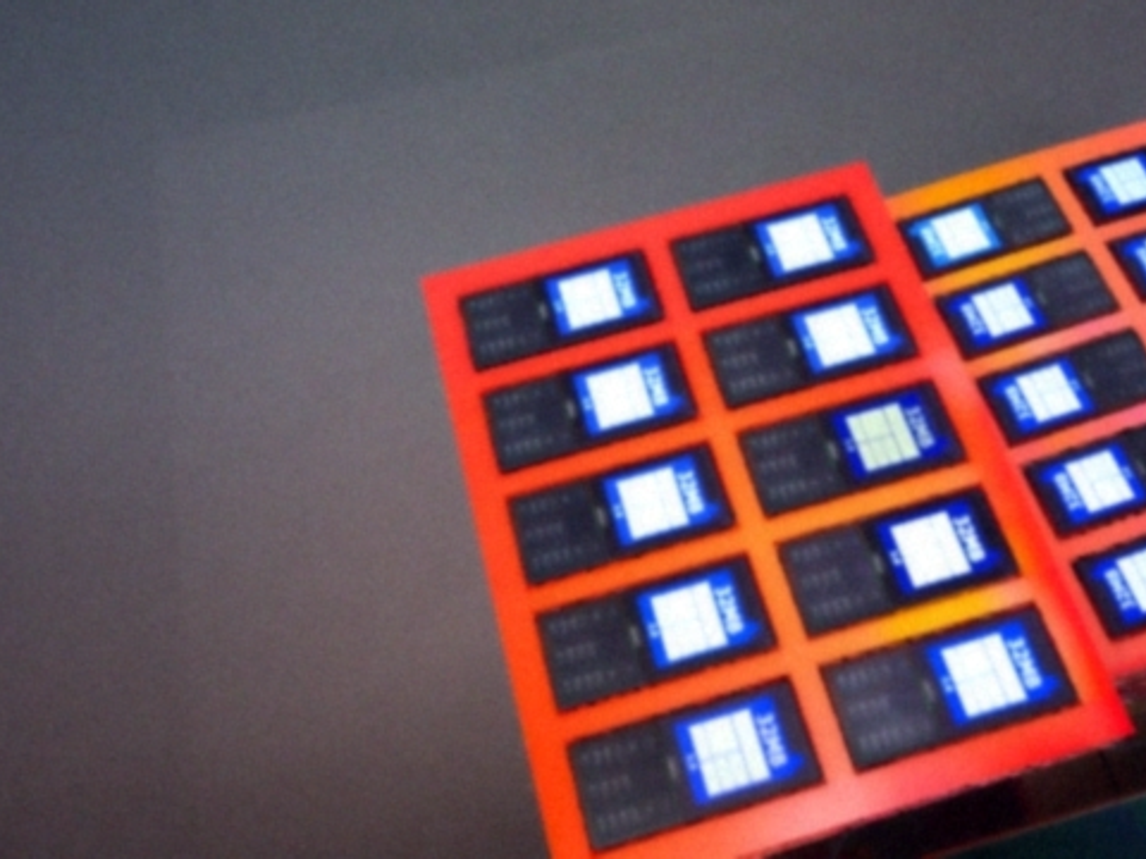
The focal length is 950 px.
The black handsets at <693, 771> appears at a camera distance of 20.8 inches.
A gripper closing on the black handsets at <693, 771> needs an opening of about 2.3 inches.
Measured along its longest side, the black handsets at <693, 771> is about 5.3 inches.
